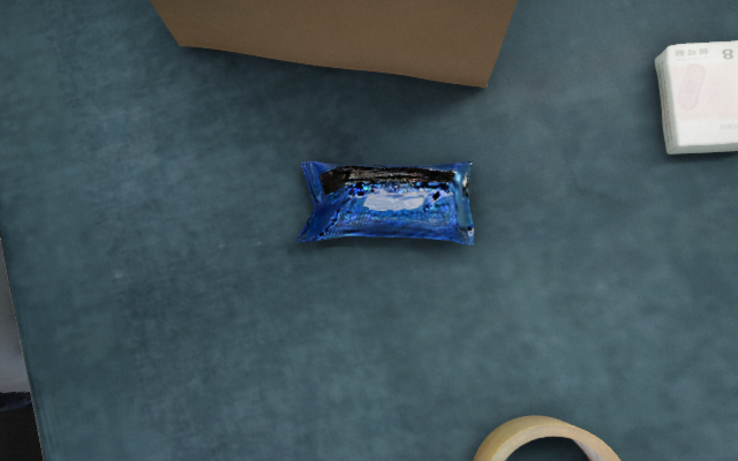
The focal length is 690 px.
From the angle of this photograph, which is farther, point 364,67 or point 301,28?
point 364,67

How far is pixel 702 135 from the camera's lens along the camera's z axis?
46.5 centimetres

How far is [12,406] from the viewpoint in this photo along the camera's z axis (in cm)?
80.6

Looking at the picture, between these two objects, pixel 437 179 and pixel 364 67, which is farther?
pixel 364 67

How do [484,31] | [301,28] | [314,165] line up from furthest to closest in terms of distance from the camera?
[314,165] > [301,28] > [484,31]

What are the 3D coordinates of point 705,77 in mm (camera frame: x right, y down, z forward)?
(230, -105, 472)

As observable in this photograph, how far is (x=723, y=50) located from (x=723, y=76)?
0.75 inches

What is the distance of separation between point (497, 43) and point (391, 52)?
0.075 m

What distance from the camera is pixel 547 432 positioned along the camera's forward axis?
0.407 metres

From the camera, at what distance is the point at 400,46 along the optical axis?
0.453 m

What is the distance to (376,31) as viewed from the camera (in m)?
0.439

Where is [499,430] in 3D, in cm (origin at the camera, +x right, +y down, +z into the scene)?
(8.4, 12.9, 44.5)

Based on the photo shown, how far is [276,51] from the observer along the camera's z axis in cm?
49.1

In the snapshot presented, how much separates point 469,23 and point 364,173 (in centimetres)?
11.7

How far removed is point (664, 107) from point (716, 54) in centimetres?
4.8

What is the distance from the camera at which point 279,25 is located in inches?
17.72

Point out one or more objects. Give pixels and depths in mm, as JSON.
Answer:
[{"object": "blue snack packet", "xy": [369, 209], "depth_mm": 454}, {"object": "yellow tape", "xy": [489, 451], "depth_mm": 421}]

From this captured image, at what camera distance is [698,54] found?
47.4 cm
